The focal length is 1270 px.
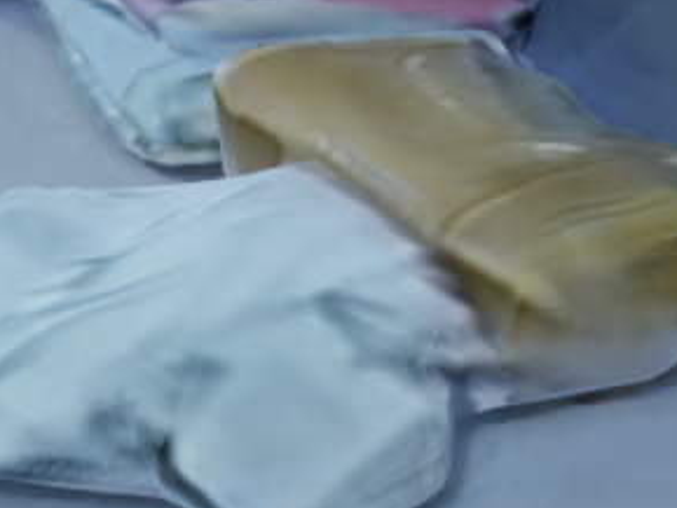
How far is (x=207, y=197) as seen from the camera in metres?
0.658

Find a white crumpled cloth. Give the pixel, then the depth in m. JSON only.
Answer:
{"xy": [343, 366], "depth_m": 0.571}

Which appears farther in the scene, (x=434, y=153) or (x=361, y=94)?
(x=361, y=94)

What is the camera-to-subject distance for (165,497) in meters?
0.547

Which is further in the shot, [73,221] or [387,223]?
[387,223]

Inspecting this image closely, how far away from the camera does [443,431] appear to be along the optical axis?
57.4cm

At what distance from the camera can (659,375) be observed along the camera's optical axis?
69.9cm

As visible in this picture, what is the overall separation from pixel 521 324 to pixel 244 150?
273 mm

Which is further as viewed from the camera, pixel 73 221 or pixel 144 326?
pixel 73 221

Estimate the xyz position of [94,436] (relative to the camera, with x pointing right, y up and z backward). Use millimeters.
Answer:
(-102, -77, -533)

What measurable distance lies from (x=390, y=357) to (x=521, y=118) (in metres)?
0.259

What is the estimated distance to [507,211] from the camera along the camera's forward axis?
0.651m

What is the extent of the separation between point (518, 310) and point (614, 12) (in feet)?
1.342

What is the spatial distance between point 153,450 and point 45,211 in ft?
0.489

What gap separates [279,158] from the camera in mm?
789

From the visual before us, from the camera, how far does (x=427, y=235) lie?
2.157 feet

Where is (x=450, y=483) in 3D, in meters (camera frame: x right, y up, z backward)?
(0.052, -0.107, -0.587)

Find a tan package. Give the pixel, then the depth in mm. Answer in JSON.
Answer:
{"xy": [624, 270], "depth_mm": 626}

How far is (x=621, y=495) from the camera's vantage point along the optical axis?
1.934ft
